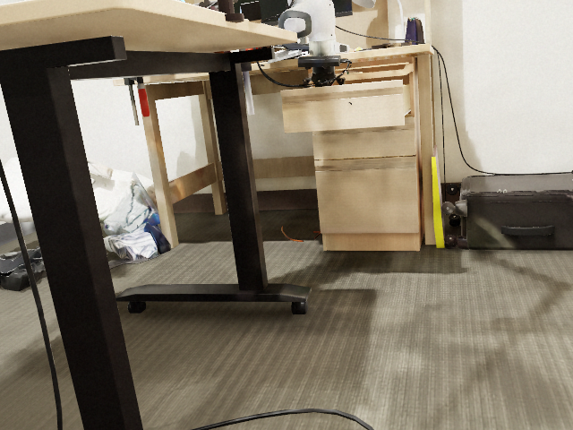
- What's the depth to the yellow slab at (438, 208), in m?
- 2.01 meters
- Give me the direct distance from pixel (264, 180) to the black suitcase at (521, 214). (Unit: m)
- 1.44 meters
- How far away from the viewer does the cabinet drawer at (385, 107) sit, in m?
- 1.61 meters
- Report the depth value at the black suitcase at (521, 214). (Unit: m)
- 1.87 meters
